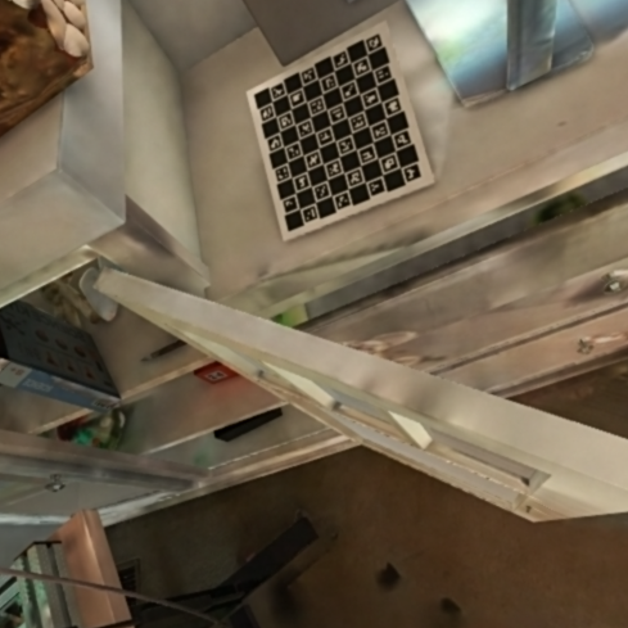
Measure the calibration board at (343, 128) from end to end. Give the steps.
Actual size ≈ 17.6 cm
Edge pixels: (262, 153), (412, 108)
Apparent size = √((412 − 262)² + (153 − 108)²) = 157 px
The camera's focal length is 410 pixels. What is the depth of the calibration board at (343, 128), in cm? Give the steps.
Depth = focal length × actual size / apparent size = 410 × 17.6 / 157 = 46.0 cm
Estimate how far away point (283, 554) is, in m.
1.148
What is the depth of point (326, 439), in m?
1.226
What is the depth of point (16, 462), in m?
0.815
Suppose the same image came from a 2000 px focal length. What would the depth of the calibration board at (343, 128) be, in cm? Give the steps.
Depth = focal length × actual size / apparent size = 2000 × 17.6 / 157 = 224.2 cm
